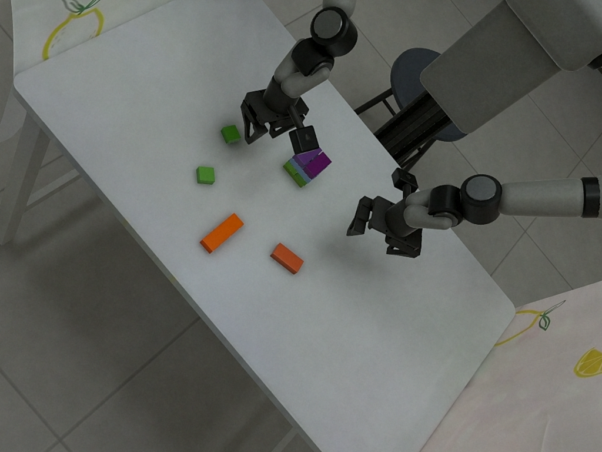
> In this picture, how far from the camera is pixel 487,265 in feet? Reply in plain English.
About 8.4 ft.
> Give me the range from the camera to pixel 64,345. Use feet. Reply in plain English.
Pixel 64,345 sits about 5.8 ft away.
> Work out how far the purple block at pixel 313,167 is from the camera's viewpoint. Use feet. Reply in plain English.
4.3 ft.
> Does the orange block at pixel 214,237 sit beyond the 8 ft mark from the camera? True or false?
false
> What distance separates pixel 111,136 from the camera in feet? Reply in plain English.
About 3.9 ft from the camera.
